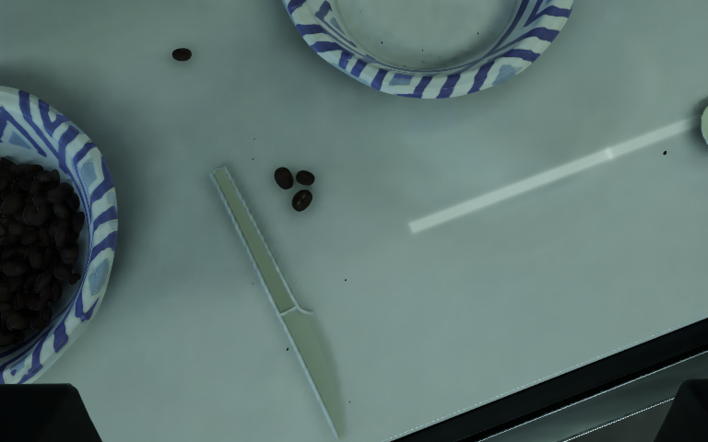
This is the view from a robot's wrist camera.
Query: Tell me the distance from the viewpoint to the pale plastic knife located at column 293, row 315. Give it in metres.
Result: About 0.337 metres.
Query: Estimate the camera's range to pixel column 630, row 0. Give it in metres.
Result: About 0.360 metres.
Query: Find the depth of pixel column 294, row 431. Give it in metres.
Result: About 0.329 metres.
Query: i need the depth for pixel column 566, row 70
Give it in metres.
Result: About 0.355 metres.
